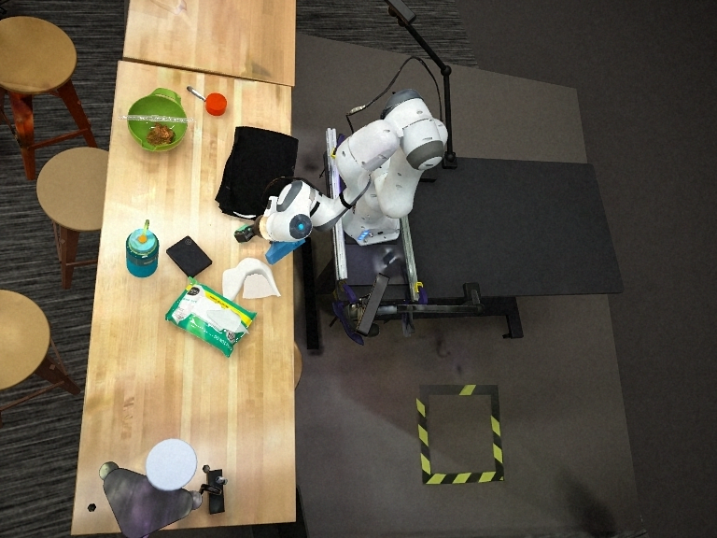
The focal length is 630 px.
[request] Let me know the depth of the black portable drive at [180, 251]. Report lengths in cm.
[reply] 198 cm
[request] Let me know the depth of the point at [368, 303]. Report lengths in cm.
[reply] 166 cm
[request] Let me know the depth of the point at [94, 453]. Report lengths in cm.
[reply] 173 cm
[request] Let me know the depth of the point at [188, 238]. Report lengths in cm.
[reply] 200 cm
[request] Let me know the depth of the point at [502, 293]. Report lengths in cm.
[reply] 238 cm
